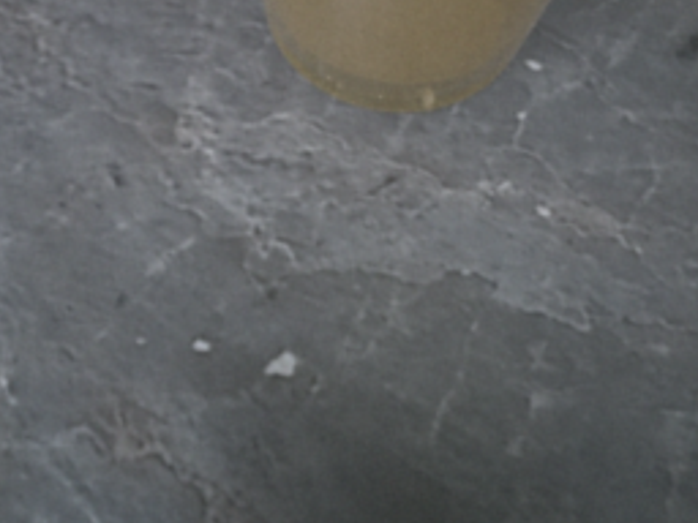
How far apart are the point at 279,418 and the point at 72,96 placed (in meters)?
0.086

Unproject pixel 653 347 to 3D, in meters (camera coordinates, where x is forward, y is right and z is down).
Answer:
(0.186, 0.060, 0.017)

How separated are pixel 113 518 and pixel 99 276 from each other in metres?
0.047

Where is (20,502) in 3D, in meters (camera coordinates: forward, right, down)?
(0.166, -0.060, 0.044)

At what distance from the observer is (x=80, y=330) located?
0.587 feet

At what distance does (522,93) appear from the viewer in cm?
20.6

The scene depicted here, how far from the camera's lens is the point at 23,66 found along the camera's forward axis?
20.1cm

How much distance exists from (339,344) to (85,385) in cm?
5.0

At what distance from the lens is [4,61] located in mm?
201

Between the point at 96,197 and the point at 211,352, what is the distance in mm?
43

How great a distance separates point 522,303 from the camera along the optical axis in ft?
0.615

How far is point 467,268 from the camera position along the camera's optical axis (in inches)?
7.46

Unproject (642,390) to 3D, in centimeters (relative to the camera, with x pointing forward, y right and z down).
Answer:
(18.2, 5.7, 2.5)

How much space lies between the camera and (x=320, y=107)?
20.2cm

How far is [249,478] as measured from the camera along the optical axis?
0.171m

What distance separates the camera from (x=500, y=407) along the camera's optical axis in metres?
0.179
